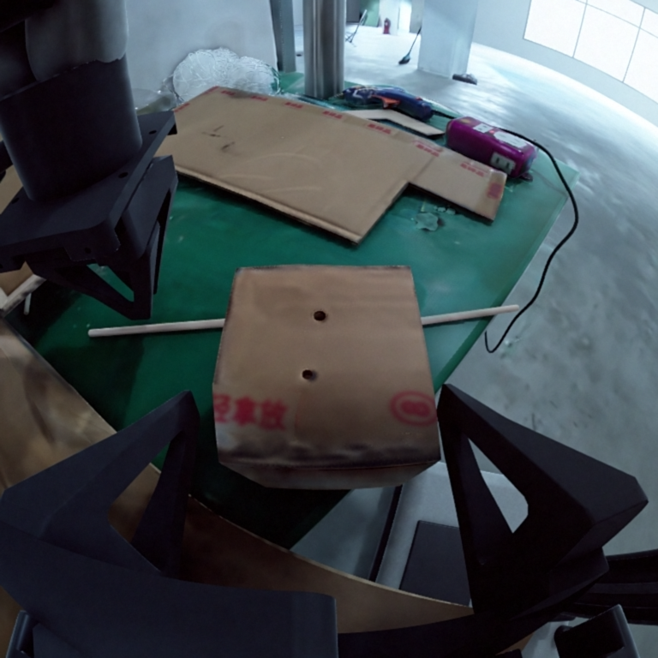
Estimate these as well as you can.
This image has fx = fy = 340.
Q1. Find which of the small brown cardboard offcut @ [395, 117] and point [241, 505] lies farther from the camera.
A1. the small brown cardboard offcut @ [395, 117]

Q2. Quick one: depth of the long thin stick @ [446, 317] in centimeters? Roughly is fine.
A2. 20 centimetres

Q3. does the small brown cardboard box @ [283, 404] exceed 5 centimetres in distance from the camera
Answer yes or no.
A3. yes

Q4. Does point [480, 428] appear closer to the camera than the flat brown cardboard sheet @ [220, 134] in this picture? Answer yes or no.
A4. yes

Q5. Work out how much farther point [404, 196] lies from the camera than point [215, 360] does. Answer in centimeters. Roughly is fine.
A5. 9 centimetres

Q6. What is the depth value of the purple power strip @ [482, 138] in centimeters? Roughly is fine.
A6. 31 centimetres

